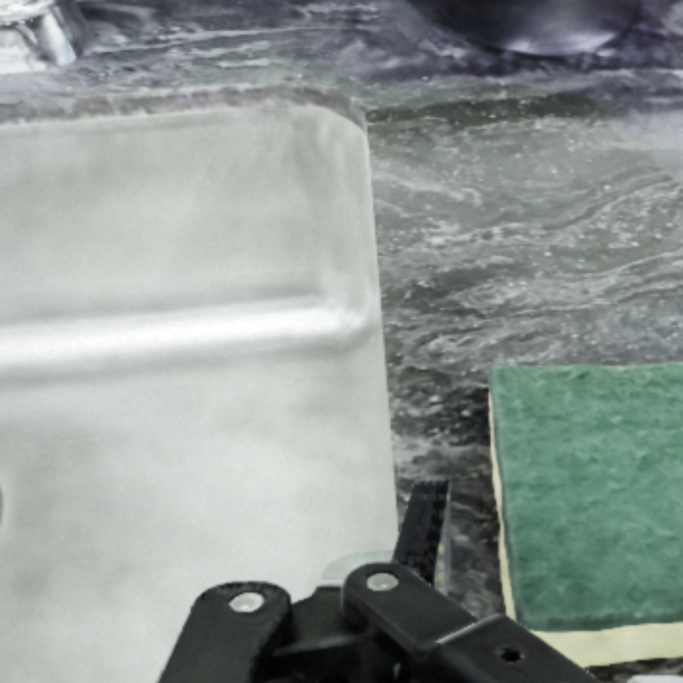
What's the straight distance from pixel <401, 354> over to pixel <599, 583> (centimeters)?

11.1cm.

What is the depth separation between pixel <599, 583> and pixel <401, 354>, the farther of the two (centimeters)?

9.4cm.

How far away does pixel <83, 127> sit from the point where this was shot (centimeters)?

41.3cm.

Which is closer to the camera if you compare pixel <533, 630> and pixel <364, 412>?

Pixel <533, 630>.

Range to pixel <189, 181> (centimeters)?

43.0cm.

Let me know the depth of pixel <202, 162>. In centimeters, please.

42.2cm.

